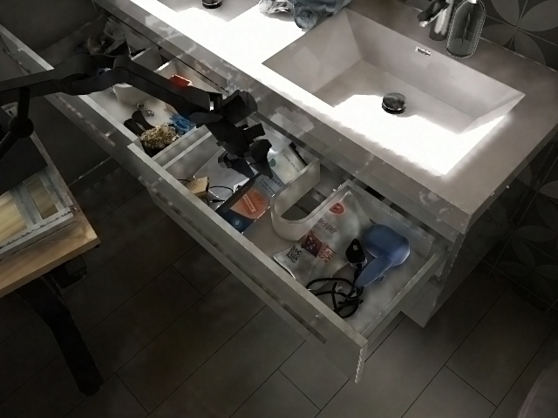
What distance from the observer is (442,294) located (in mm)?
1336

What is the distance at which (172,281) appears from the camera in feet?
6.392

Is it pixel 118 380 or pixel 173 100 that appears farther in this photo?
pixel 118 380

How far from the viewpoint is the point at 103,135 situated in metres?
1.329

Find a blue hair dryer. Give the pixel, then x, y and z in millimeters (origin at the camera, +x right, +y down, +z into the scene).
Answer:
[384, 238], at (247, 69, 1191)

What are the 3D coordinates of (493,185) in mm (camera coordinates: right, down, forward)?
(436, -49, 1026)

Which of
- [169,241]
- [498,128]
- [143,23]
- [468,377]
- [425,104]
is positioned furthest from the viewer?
[169,241]

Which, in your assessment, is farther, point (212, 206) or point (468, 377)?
point (468, 377)

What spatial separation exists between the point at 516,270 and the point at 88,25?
172.3 centimetres

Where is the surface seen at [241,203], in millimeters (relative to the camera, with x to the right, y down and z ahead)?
(-93, -14, 1267)

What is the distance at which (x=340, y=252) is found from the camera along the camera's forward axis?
3.968 feet

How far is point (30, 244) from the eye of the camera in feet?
3.836

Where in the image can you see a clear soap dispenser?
[463,16]

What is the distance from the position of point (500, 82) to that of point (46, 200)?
3.755ft

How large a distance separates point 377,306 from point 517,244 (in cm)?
76.8

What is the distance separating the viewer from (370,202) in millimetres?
1252

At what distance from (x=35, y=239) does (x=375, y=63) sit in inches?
39.84

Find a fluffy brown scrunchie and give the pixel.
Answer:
(154, 134)

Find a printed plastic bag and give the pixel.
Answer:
[334, 227]

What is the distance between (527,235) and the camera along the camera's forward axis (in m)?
1.621

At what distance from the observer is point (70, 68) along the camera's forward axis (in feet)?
3.455
